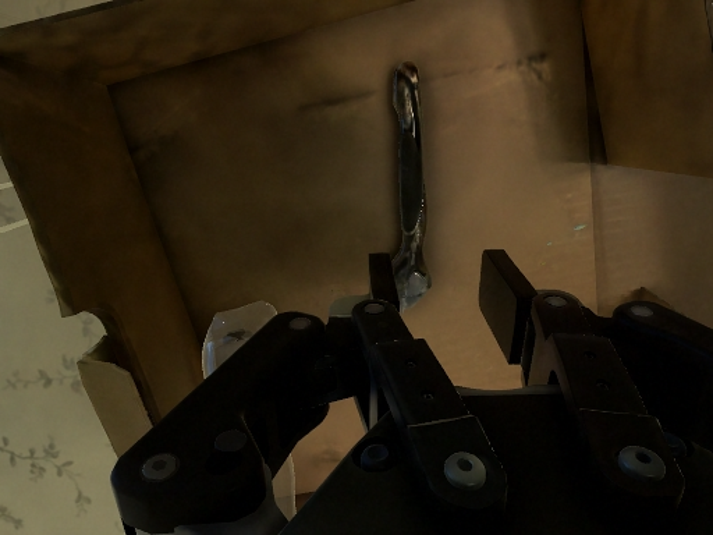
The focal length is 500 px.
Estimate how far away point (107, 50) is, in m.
0.207
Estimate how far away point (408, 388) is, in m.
0.091
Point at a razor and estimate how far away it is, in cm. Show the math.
Pixel: (411, 131)
Edges: (401, 64), (413, 306)
Size in pixels = √((413 - 401)² + (306 - 64)²) = 242 px
True size ≈ 12.7 cm
Depth = focal length · true size / size in pixels = 500 · 12.7 / 242 = 26.2 cm
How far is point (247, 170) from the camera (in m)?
0.272
